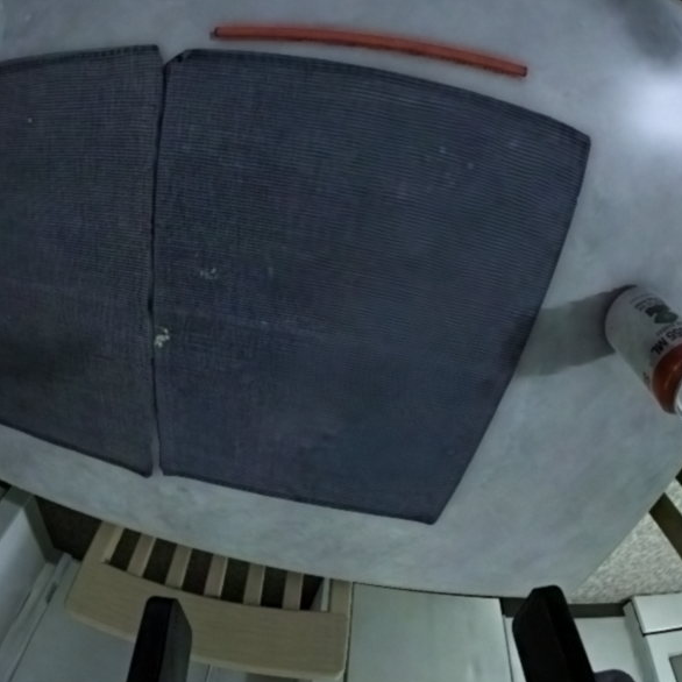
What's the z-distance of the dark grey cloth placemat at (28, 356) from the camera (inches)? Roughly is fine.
16 in
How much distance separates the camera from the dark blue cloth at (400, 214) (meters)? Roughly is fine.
0.33 m
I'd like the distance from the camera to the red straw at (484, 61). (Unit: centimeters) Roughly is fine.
27 cm
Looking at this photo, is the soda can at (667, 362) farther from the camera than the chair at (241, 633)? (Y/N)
N
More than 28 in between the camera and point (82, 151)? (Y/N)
N
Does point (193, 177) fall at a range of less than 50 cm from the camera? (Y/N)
Y
